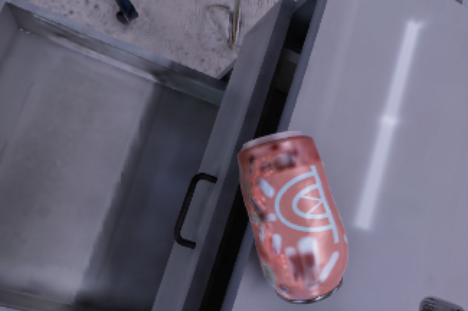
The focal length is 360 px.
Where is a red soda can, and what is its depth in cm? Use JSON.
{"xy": [288, 232], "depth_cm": 25.2}
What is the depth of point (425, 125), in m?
0.37
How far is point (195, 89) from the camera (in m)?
0.77
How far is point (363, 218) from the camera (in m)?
0.34
